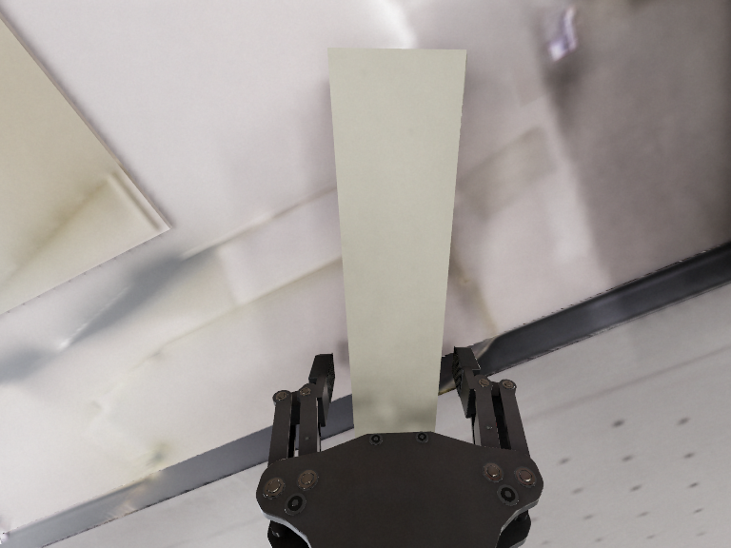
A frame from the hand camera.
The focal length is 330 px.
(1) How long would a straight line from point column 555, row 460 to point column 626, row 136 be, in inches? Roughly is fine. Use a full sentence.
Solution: Point column 626, row 136 lies at a distance from point column 555, row 460 of about 8 in.
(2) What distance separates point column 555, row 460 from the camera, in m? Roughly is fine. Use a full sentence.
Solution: Point column 555, row 460 lies at roughly 0.22 m from the camera.
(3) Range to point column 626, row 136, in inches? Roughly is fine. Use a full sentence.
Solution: In camera coordinates, point column 626, row 136 has a depth of 5 in.
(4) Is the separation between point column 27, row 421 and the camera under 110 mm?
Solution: no
